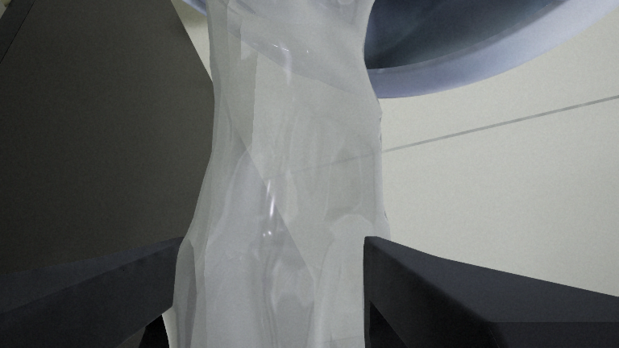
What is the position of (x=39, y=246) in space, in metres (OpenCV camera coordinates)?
(-0.099, 0.027, 0.248)

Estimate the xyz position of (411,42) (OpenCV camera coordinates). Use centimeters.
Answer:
(3.0, -3.9, 20.2)

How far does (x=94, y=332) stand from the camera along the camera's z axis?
74 mm

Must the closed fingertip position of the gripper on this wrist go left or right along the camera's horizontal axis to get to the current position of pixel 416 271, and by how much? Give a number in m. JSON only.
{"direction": "right", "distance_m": 0.018}

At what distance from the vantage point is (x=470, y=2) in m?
0.190

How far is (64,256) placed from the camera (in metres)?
0.261

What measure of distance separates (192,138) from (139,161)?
0.269 feet

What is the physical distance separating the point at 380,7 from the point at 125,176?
15.7 cm

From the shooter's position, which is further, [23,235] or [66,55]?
[66,55]

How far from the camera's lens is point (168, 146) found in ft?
1.256

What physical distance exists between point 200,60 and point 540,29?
357 mm

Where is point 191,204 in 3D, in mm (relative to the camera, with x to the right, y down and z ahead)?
(-69, 18, 397)

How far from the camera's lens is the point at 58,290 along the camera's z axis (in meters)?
0.066

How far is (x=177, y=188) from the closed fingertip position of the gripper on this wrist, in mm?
263

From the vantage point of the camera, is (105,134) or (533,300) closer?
(533,300)

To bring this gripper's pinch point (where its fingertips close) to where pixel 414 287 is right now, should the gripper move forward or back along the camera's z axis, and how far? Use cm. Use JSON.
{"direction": "back", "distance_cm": 5.2}

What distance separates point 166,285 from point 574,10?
0.095 meters

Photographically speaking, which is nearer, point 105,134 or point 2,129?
point 2,129

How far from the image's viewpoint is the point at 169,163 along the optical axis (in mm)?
379

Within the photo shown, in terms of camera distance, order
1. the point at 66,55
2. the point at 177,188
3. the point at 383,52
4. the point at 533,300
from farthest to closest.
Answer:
the point at 177,188, the point at 66,55, the point at 383,52, the point at 533,300

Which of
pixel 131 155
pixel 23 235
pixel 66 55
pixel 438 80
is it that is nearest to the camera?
pixel 438 80

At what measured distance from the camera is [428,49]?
0.189m

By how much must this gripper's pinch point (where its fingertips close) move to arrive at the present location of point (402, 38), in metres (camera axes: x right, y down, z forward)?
(0.035, -0.060, 0.083)

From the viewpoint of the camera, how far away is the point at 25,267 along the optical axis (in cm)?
23.8

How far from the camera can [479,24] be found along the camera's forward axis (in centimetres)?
17.7

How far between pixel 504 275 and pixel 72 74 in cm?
26.2

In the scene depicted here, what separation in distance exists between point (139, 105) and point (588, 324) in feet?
1.084
